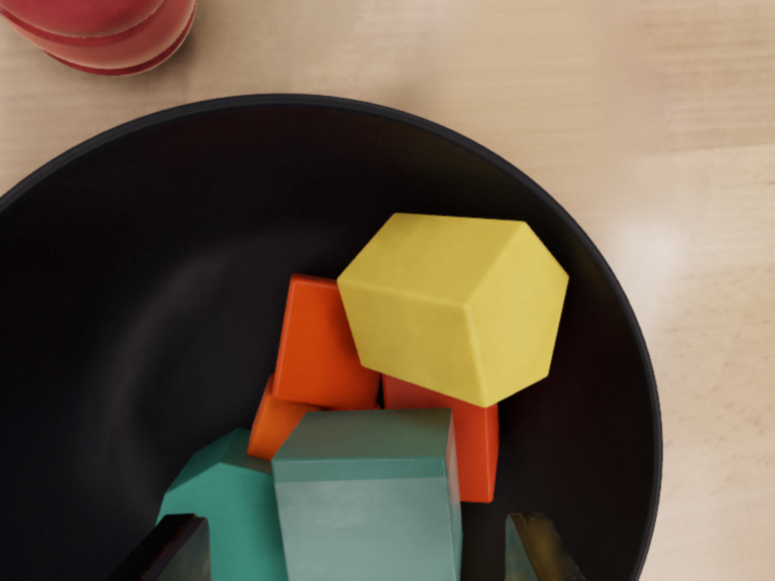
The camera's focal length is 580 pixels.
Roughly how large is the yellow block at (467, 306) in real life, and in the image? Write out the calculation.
Actual size ≈ 5.3 cm
Opposite edges: (337, 278), (557, 326)
Size in the image = sqrt((557 - 337)^2 + (326 - 278)^2) = 225 px
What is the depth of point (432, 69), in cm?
18.3
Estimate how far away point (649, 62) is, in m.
0.193
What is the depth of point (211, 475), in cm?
14.8
